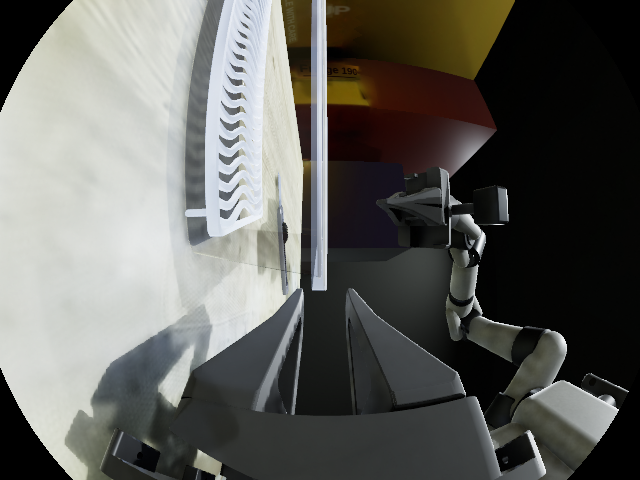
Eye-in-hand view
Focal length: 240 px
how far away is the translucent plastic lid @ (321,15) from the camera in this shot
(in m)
Estimated at 0.070 m.
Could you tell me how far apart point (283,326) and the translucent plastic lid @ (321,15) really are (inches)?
Roughly 5.0 in in a straight line.
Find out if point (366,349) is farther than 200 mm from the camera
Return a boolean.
false
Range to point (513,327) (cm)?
Roughly 37.1 cm.
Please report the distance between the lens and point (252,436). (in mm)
35 mm.
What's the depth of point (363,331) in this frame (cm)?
Point (363,331) sits about 7.2 cm away.
